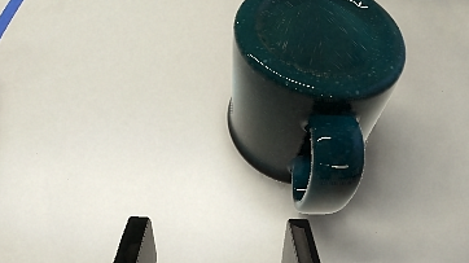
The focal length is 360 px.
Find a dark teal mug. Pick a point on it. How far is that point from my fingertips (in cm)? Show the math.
Where the fingertips would meet: pixel (218, 237), depth ≈ 12.3 cm
Dark teal mug: pixel (302, 68), depth ≈ 16.3 cm
Forward = object depth - fingertip depth = 16.3 - 12.3 = 4.0 cm
Right of the fingertips ≈ 3.8 cm
Down from the fingertips ≈ -7.0 cm
Total distance = √(forward² + right² + down²) = √(4.0² + 3.8² + (-7.0)²) = 8.9 cm
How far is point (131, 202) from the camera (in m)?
0.23
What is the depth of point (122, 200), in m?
0.23
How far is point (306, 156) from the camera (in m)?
0.20
